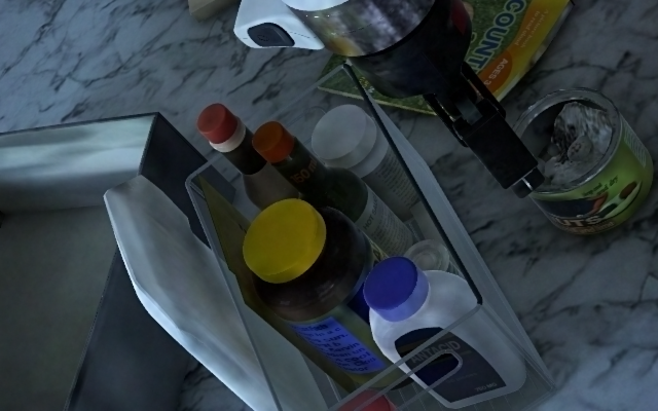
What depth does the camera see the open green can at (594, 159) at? 108.8 centimeters
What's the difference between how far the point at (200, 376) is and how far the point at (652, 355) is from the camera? 19.2 centimeters
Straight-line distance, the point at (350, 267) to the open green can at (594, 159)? 20.0 centimeters
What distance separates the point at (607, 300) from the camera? 106.1 centimeters
